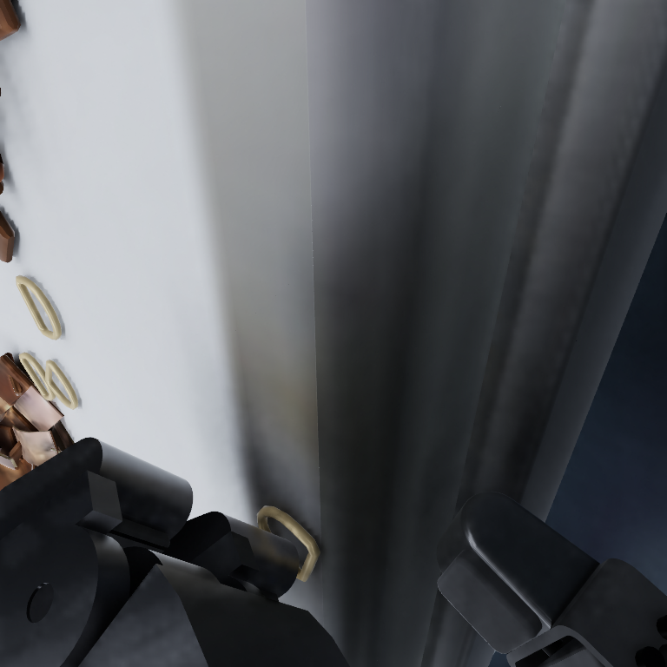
(1) Which is nearer in depth, the spot at x=592, y=638 or the spot at x=29, y=395?
Solution: It's the spot at x=592, y=638.
(2) Give the depth of the spot at x=538, y=2 relative to the camera.
Solution: It's 7 cm away.
(3) how far apart the spot at x=651, y=453 and the spot at x=268, y=513
Solution: I get 98 cm.
(4) What's the distance from my viewpoint to the spot at x=268, y=513?
Solution: Estimated at 13 cm.
(5) For this image, is the spot at x=541, y=455 less than 30 cm away from the camera?
Solution: Yep
(6) Checking: how far is the spot at x=191, y=473 from my camera right now?
Solution: Depth: 16 cm.
(7) How far does the camera sit from the spot at x=651, y=453?
Solution: It's 94 cm away.
